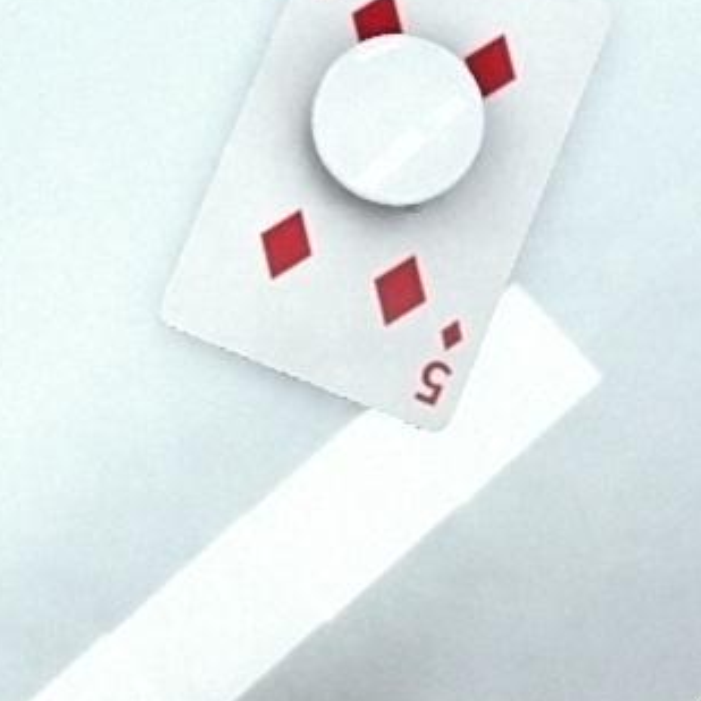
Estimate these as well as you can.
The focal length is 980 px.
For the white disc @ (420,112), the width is 3.0cm.
